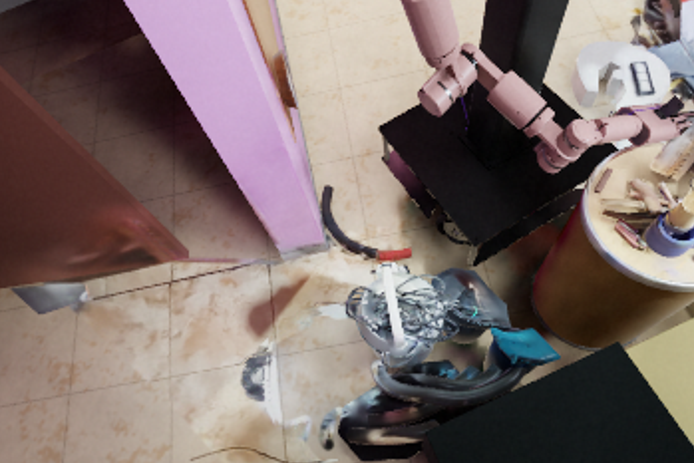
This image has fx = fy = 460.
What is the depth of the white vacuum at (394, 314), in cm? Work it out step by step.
True span ≈ 28.7 cm
Opposite edges: (394, 262), (394, 357)
Apparent span = 357 - 262 = 95 px
Distance = focal length · true span / apparent span = 460 · 28.7 / 95 = 139.0 cm
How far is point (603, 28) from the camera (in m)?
2.06
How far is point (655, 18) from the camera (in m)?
2.02
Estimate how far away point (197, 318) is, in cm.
178.0
